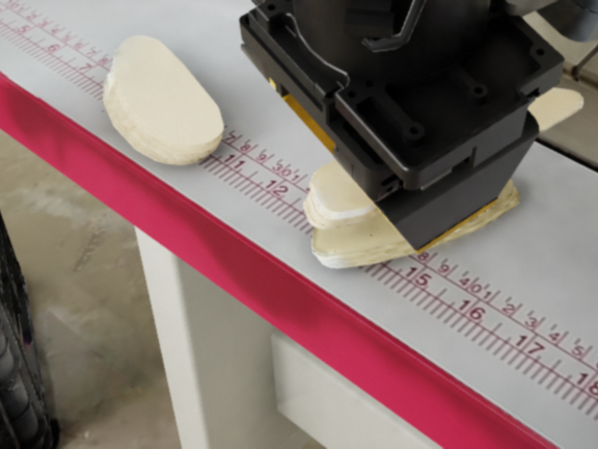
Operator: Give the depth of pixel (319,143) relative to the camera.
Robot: About 44 cm
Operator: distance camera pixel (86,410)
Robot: About 130 cm
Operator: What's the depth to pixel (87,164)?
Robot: About 47 cm
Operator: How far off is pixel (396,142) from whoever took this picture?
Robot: About 27 cm
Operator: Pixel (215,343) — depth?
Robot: About 90 cm
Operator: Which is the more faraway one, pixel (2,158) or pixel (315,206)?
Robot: Pixel (2,158)
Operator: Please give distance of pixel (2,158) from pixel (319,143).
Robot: About 132 cm
